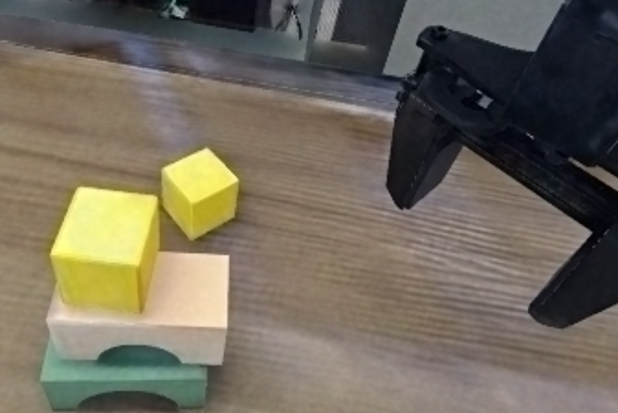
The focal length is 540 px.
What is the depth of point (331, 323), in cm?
25.7
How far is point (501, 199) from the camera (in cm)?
32.6
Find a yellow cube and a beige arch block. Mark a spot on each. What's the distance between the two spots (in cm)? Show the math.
Yellow cube: at (186, 188), depth ≈ 26.8 cm
Beige arch block: at (198, 278), depth ≈ 20.0 cm
Gap across the image ≈ 3.0 cm
Depth gap = 26.8 − 20.0 = 6.8 cm
Straight-line distance = √(gap across the image² + depth gap²) = √(3.0² + 6.8²) = 7.4 cm
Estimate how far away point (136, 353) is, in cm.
20.8
